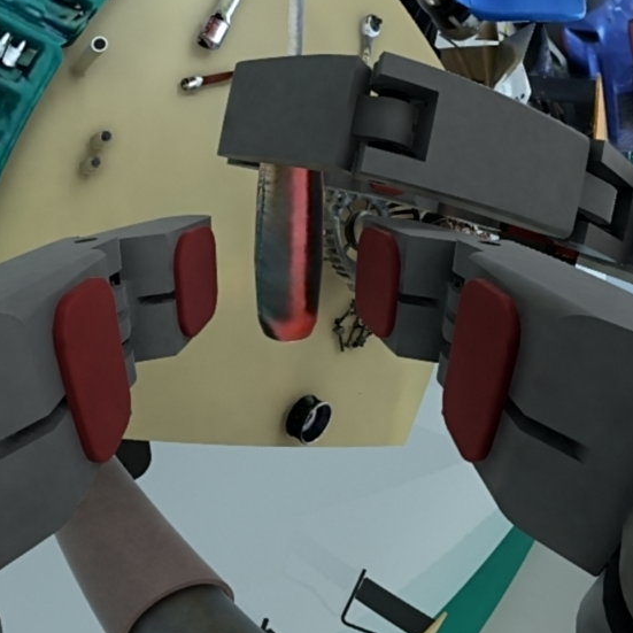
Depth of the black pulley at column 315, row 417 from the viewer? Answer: 51.6 cm
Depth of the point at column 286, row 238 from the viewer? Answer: 15.3 cm
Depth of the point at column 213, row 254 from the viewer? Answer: 12.8 cm
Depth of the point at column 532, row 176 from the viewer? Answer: 10.7 cm
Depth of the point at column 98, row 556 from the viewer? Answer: 35.3 cm
